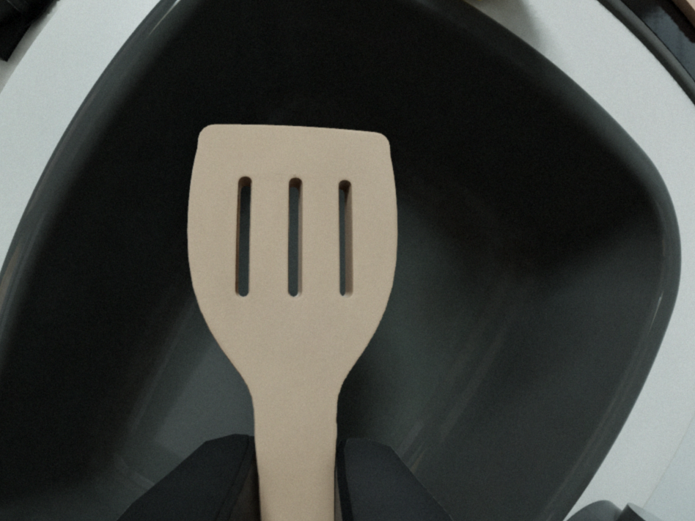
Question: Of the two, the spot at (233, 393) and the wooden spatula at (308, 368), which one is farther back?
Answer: Farther: the spot at (233, 393)

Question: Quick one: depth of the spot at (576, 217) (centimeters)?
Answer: Maybe 11.7 cm.

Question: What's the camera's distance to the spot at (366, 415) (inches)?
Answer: Around 5.4 in.

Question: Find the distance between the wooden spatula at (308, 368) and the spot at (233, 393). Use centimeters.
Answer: Estimated: 8.1 cm.

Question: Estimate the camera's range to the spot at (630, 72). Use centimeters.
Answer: 9.4 cm.

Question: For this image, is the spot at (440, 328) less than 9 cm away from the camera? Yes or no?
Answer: No

